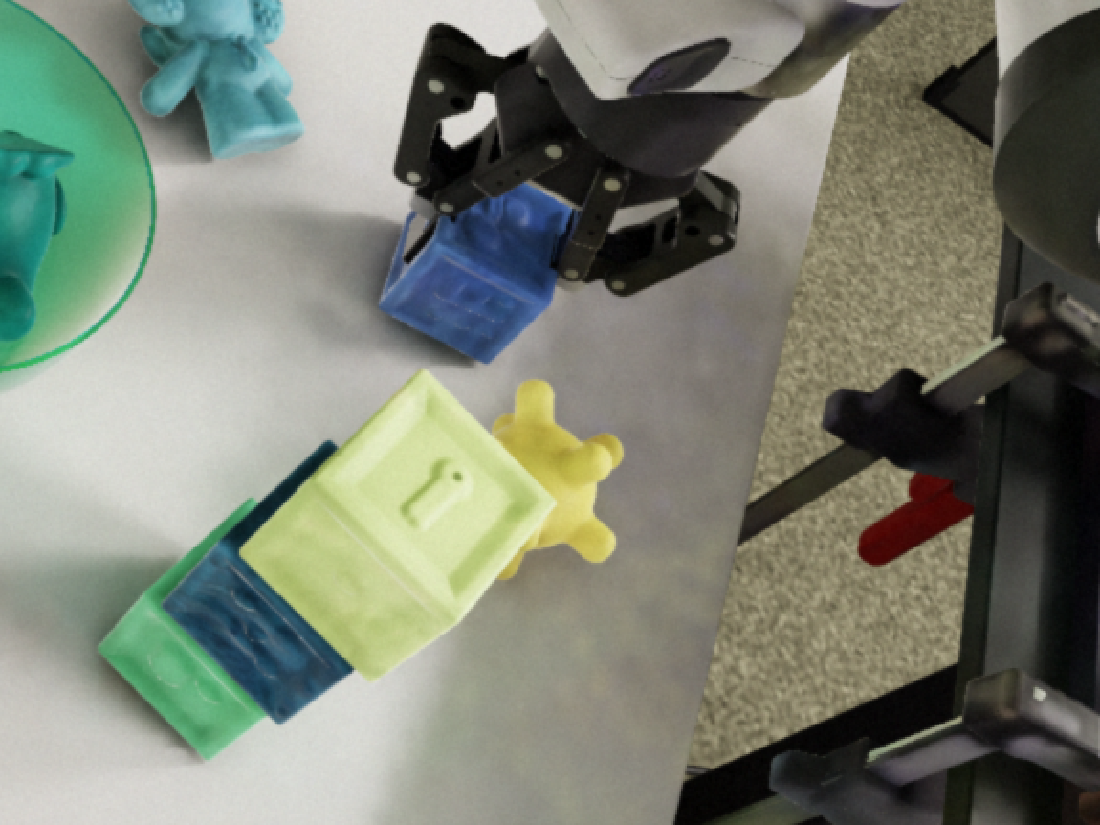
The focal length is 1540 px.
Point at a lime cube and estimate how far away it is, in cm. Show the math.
Location: (442, 506)
Opposite edges: (310, 624), (495, 439)
Size in the image = √((495 − 310)² + (624 − 439)²) = 262 px
Physical size ≈ 7.4 cm
Depth = focal length × physical size ÷ size in the image = 1540 × 7.4 ÷ 262 = 43.5 cm
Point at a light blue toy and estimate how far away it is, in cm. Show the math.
Location: (198, 16)
Opposite edges: (151, 59), (277, 38)
Size in the image = √((277 − 151)² + (59 − 38)²) = 128 px
Physical size ≈ 5.5 cm
Depth = focal length × physical size ÷ size in the image = 1540 × 5.5 ÷ 128 = 66.2 cm
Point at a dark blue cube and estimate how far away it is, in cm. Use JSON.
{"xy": [219, 590], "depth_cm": 45.6}
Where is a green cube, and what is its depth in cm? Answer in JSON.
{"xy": [224, 716], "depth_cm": 49.7}
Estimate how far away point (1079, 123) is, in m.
0.383
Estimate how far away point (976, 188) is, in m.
2.032
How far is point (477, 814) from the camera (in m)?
0.562
